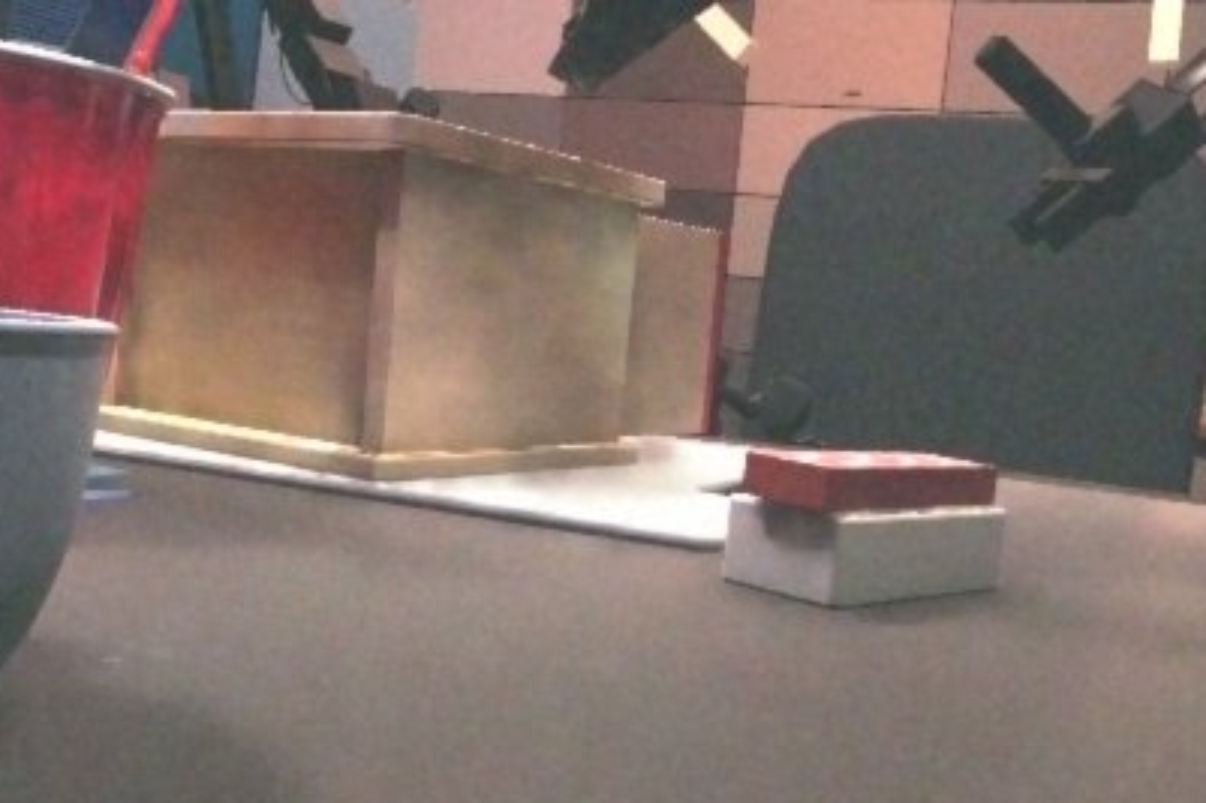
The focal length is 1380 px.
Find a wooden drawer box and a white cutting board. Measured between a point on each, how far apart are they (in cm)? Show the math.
Wooden drawer box: pixel (308, 254), depth ≈ 44.0 cm
White cutting board: pixel (621, 509), depth ≈ 41.4 cm
Offset in the image plane ≈ 12.9 cm
Depth offset = 44.0 - 41.4 = 2.6 cm
Total distance = √(offset in the image plane² + depth offset²) = √(12.9² + 2.6²) = 13.2 cm
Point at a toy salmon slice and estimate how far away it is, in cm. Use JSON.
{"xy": [912, 488], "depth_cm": 33.5}
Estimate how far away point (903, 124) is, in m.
1.366
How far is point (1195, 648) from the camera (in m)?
0.315
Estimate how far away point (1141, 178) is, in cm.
84.4
